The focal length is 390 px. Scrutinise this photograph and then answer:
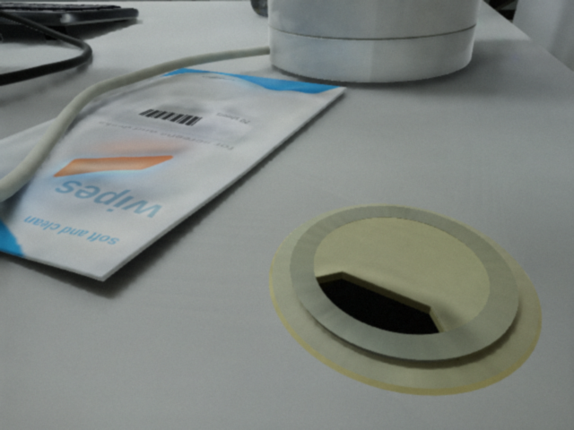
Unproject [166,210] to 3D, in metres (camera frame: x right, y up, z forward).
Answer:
(-0.041, 0.001, 0.134)

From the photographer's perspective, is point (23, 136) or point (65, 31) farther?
point (65, 31)

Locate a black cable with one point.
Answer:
(65,64)

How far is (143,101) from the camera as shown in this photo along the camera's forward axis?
228 mm

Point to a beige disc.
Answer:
[460,269]

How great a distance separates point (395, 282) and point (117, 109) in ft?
0.601

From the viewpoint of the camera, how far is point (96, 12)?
1.458 ft

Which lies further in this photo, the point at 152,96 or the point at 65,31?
the point at 65,31

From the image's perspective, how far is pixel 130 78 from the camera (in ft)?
0.814

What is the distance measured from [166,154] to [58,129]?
6.1 centimetres

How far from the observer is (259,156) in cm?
17.1

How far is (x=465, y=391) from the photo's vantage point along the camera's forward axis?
0.274ft

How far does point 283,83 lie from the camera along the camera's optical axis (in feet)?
0.830

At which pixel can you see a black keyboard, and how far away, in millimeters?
(91, 12), 438 millimeters

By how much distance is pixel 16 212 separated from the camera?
137mm

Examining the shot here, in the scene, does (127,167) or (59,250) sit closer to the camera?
(59,250)

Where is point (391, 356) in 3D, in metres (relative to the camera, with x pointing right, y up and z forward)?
(0.023, -0.032, 0.088)

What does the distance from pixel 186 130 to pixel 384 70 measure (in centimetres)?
13.8

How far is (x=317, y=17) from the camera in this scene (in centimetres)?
24.8

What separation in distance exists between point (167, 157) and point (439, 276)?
11.9cm
